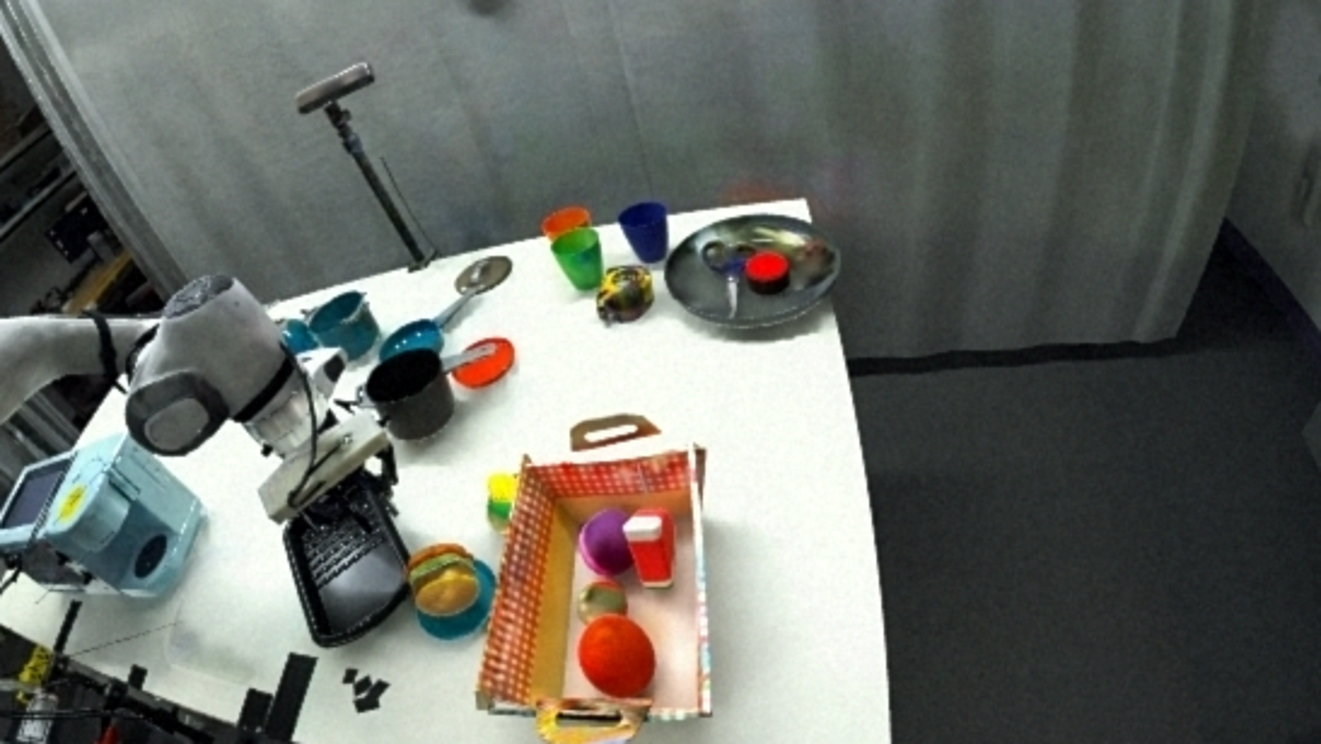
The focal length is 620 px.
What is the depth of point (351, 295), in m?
1.026
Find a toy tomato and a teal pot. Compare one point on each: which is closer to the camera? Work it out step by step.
Toy tomato: at (624, 655), depth ≈ 47.1 cm
Teal pot: at (322, 320), depth ≈ 102.3 cm
Compare the depths: 47.1 < 102.3
Closer to the camera: toy tomato
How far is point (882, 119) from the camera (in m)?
1.082
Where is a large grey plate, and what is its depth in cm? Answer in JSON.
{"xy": [793, 245], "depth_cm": 87.4}
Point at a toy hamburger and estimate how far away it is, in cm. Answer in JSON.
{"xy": [445, 564], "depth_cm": 59.3}
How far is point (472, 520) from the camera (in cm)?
71.1
